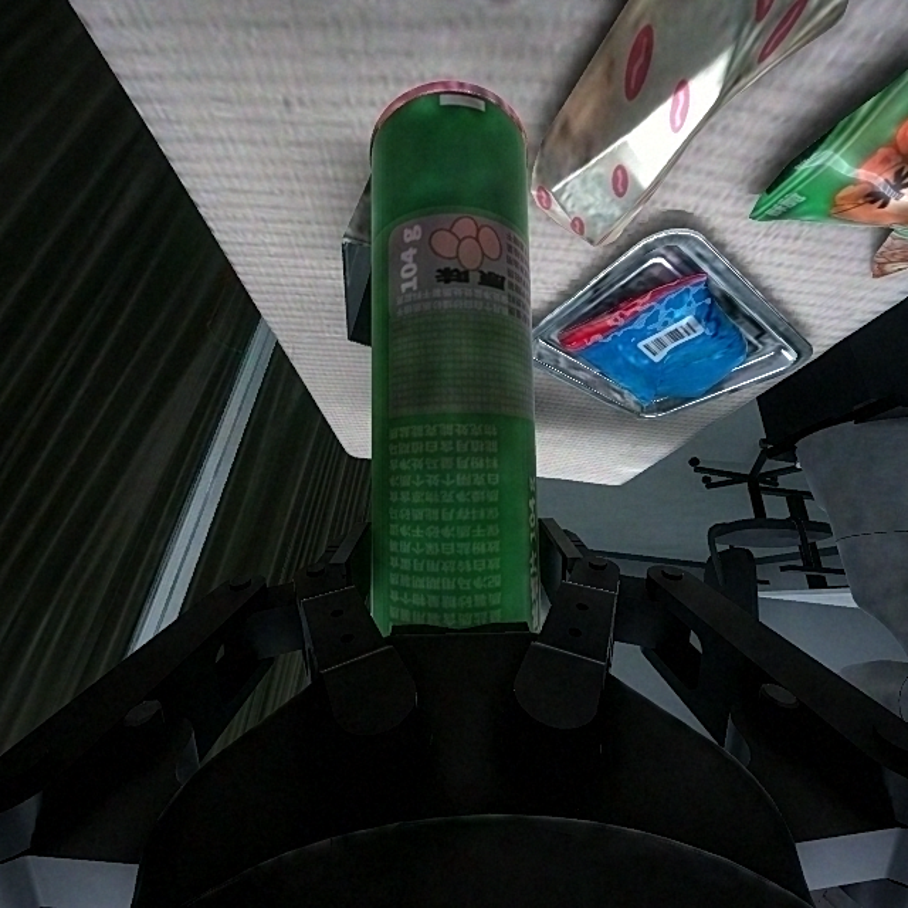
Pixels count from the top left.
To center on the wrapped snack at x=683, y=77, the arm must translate right.
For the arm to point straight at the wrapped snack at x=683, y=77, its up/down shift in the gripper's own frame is 0.212 metres up.
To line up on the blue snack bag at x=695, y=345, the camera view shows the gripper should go up.
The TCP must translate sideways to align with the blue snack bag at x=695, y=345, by 0.233 metres right.
